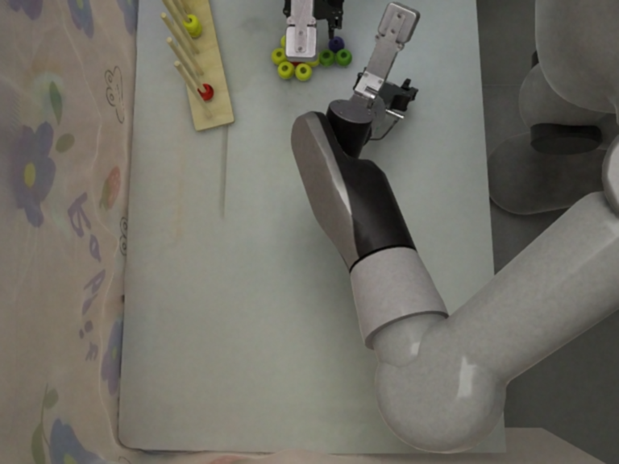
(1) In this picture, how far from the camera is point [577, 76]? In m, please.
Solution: 0.66
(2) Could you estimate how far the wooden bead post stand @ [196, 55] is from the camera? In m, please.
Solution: 1.13
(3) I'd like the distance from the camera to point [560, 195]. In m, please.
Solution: 1.33
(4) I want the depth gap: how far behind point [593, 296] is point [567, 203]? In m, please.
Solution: 0.76
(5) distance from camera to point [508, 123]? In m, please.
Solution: 1.55
